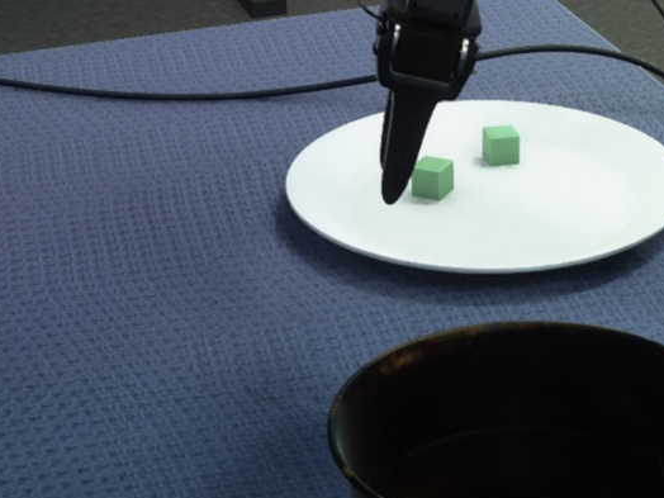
Q1. distance from camera to the spot at pixel (535, 127)?
A1. 1.27m.

Q2. Estimate how far from the lens the spot at pixel (197, 183) is.
A2. Estimated at 1.24m.

Q3. need distance the spot at pixel (70, 81) to the spot at pixel (632, 344)
A3. About 0.65m, straight-line.

Q4. Depth of the spot at pixel (152, 166) from the viewer?
A4. Approximately 1.26m.

Q5. Quick one: depth of the spot at pixel (632, 344)?
A5. 0.86m or so.

Q6. The spot at pixel (392, 366) nearer to the lens than the spot at pixel (318, 228)?
A6. Yes.

